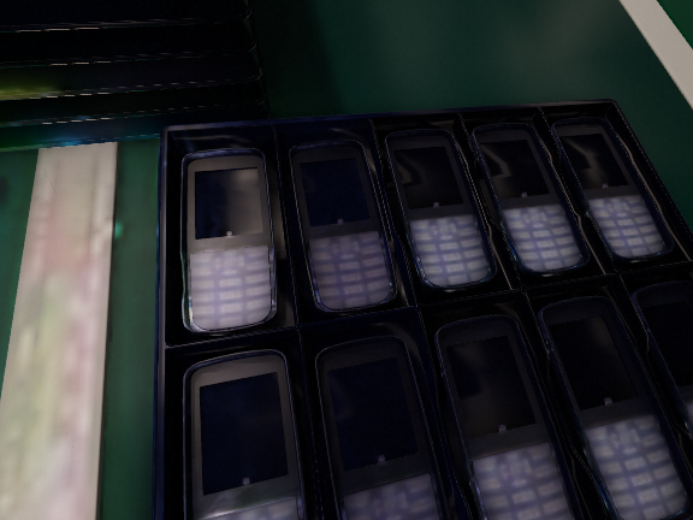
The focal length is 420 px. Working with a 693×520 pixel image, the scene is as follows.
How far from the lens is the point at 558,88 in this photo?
13.29 inches

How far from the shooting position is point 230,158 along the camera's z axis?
0.282 m

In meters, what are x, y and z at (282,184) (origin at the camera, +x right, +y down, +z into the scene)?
(-0.039, -0.047, 0.267)

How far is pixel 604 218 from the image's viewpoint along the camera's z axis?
10.69 inches

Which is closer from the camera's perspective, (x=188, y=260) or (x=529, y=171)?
(x=188, y=260)

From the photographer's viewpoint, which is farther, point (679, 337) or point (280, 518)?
point (679, 337)

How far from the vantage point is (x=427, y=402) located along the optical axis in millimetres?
220

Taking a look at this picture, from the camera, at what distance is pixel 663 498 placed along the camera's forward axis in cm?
19.8

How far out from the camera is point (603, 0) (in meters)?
0.396

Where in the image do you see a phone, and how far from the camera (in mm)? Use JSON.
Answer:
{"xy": [443, 265], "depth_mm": 252}

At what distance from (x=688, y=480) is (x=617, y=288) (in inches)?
4.23

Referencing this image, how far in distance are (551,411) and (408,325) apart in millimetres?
91

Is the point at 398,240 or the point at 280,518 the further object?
the point at 398,240

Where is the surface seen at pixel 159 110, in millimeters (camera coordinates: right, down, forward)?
(-116, -94, 275)

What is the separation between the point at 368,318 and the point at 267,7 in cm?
28.9

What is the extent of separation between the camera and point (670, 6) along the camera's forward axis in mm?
395

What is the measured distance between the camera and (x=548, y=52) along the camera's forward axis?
357 millimetres

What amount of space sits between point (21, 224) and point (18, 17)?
10.9 centimetres
